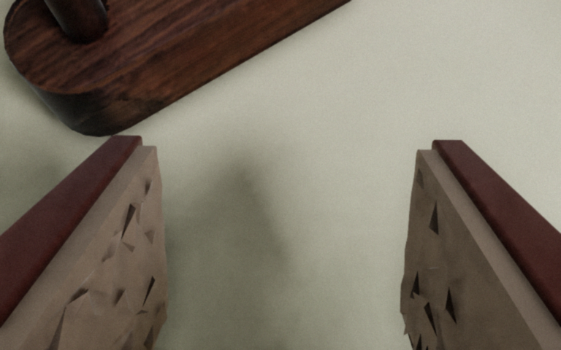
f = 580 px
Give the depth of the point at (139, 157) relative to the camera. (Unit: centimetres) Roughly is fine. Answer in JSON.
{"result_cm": 6}

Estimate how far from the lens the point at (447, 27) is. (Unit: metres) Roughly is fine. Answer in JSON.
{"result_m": 0.12}

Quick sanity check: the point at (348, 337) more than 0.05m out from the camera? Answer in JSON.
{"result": true}

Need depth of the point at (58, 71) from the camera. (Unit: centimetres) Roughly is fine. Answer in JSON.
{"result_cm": 10}

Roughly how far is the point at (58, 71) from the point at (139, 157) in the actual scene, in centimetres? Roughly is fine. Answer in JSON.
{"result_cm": 4}

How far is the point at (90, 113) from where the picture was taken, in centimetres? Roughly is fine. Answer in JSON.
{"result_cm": 11}

